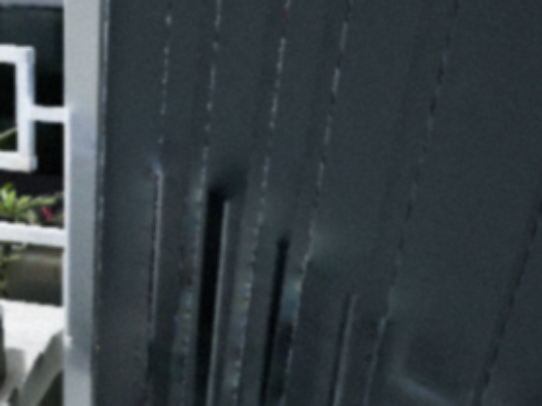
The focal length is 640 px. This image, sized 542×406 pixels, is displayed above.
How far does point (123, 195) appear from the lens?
1018 millimetres

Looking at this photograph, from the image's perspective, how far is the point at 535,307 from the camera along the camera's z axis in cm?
109.2

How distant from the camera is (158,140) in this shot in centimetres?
99.8

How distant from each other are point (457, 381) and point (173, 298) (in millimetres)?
501

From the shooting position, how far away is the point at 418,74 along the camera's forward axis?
99.7 cm

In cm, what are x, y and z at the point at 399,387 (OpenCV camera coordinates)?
(21.6, 32.1, 112.1)

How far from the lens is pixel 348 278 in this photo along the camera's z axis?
3.488ft

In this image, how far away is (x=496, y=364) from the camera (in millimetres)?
1116

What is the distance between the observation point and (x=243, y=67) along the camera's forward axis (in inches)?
38.09

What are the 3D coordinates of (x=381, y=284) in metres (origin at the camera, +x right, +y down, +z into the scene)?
(0.175, 0.137, 1.080)

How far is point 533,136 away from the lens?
3.340 feet

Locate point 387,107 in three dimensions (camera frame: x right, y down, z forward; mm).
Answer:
(160, -132, 995)

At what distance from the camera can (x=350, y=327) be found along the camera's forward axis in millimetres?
1087

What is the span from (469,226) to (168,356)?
52.9 cm

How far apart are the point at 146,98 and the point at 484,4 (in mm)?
479
